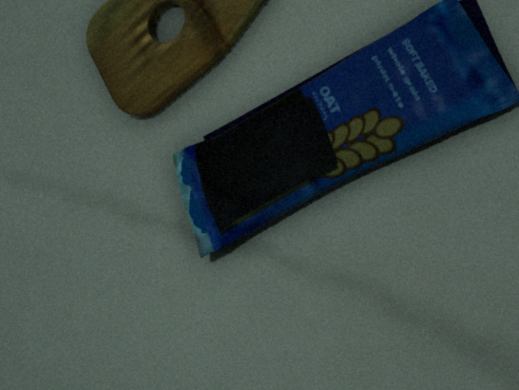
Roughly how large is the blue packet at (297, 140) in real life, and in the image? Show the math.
Real span: about 13.7 cm
Endpoints: (182, 197), (495, 43)
Apparent span = sqrt((495 - 182)^2 + (197 - 43)^2) = 349 px
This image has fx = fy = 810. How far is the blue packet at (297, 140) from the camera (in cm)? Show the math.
Distance from the camera = focal length * real span / apparent span = 810 * 13.7 / 349 = 31.8 cm
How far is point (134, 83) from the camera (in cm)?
36.2
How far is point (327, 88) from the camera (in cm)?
31.5
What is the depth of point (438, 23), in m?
0.302
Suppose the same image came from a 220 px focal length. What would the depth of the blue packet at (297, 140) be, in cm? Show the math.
Distance from the camera = focal length * real span / apparent span = 220 * 13.7 / 349 = 8.6 cm
